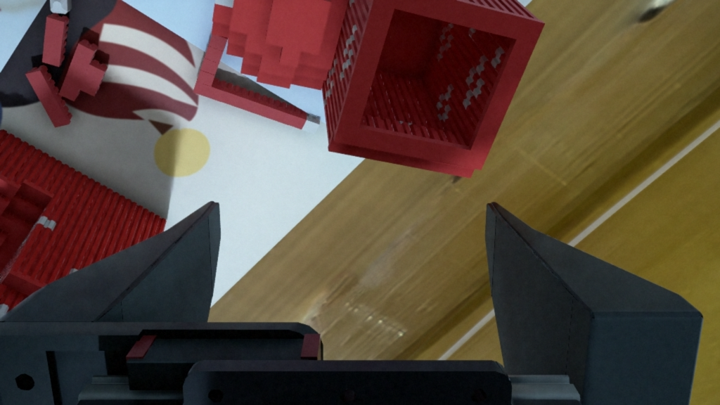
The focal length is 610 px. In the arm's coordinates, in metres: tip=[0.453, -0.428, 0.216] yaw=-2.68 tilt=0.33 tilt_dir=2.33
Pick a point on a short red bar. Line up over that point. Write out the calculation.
Short red bar: pixel (51, 53)
Where the gripper would land: (330, 85)
Gap right in the image ~ -0.122 m
Gap up in the image ~ 0.022 m
Image right, in the arm's axes = (cos(yaw), sin(yaw)) = (cos(-2.68), sin(-2.68)) = (-0.895, -0.445)
Image up, in the arm's axes = (-sin(yaw), cos(yaw)) = (0.445, -0.895)
Move = gap right * image right + gap up * image up = -0.122 * (-0.895, -0.445) + 0.022 * (0.445, -0.895) = (0.119, 0.035) m
Target = tip + move = (0.453, -0.428) + (0.119, 0.035) = (0.572, -0.393) m
Length of the move = sqrt(0.119**2 + 0.035**2) = 0.124 m
Lined up before the move (within 0.02 m)? 0.124 >= 0.02, so no
